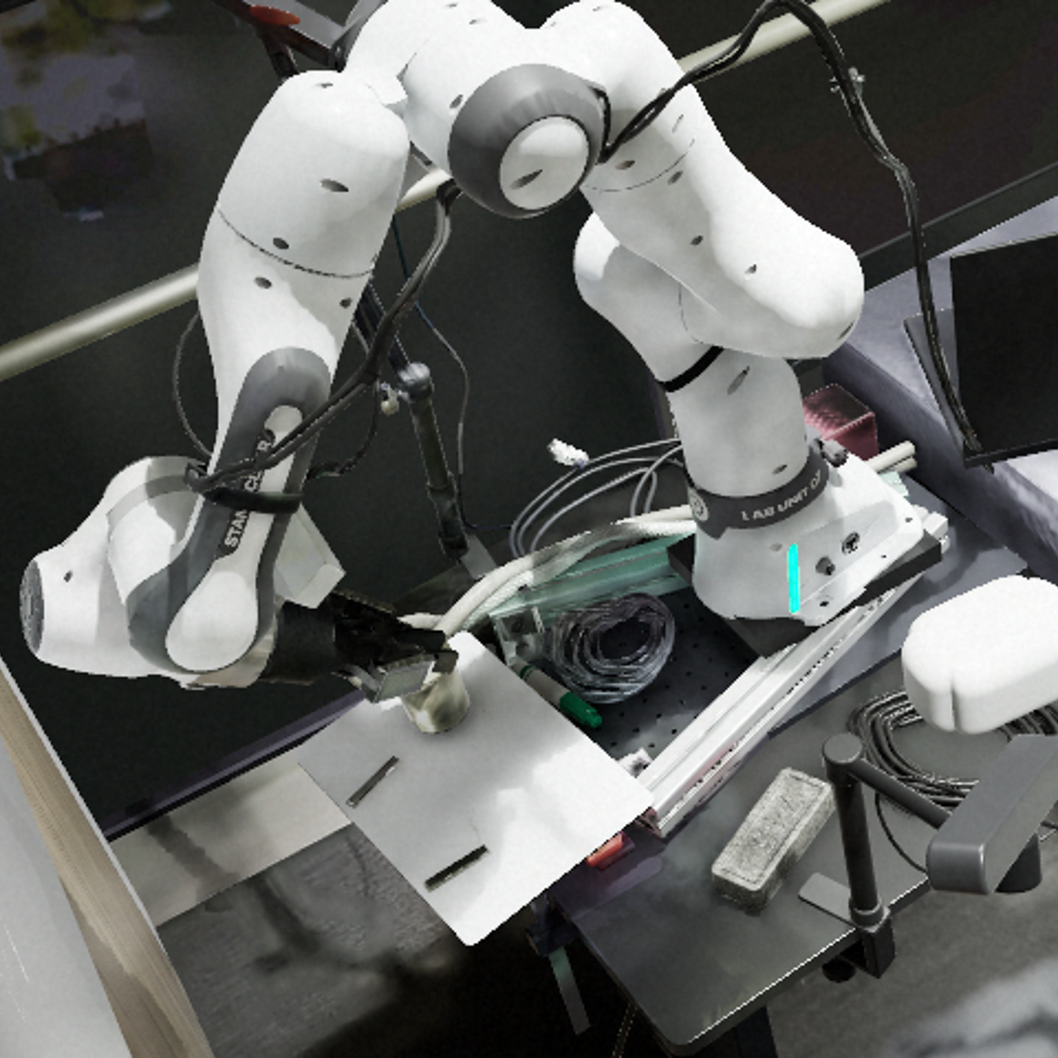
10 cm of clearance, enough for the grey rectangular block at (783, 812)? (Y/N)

Y.

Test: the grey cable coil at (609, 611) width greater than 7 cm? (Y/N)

Y.

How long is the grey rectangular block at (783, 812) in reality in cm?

13

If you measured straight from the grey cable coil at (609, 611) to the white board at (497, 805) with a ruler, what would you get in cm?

26

